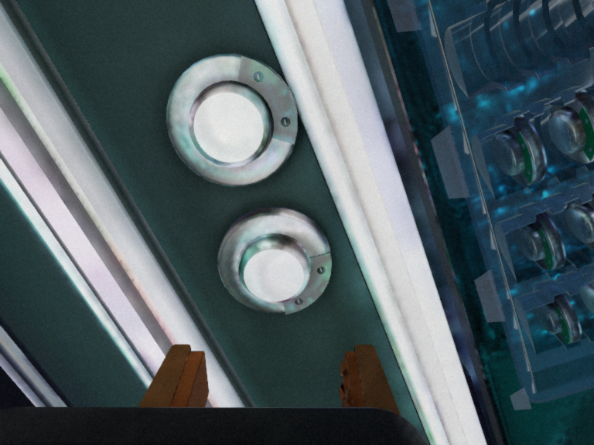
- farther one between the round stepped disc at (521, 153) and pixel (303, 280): The round stepped disc at (521, 153).
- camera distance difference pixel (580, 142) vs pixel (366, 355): 8.9 cm.
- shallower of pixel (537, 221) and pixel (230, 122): Pixel (230, 122).
